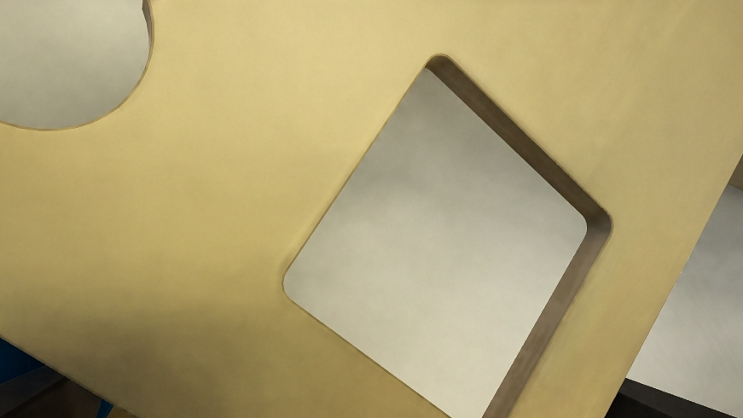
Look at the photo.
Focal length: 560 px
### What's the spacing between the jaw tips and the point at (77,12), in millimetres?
141 mm

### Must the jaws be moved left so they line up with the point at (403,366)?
No

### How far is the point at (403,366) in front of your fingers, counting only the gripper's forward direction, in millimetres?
93 mm

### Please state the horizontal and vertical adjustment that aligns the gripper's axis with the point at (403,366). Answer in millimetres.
37 mm right, 46 mm down

